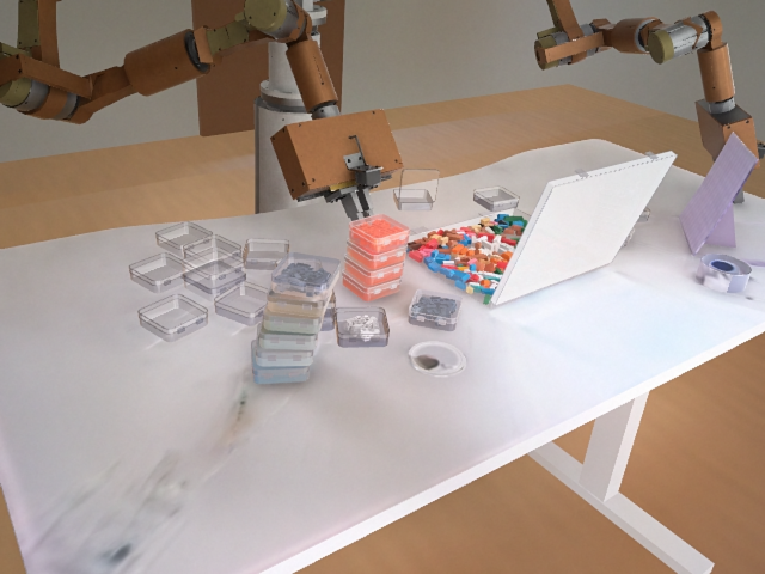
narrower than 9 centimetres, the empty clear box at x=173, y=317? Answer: yes
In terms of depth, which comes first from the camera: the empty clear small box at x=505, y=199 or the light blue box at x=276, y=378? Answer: the light blue box
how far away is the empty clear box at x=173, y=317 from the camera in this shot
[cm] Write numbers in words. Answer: seventy-four centimetres
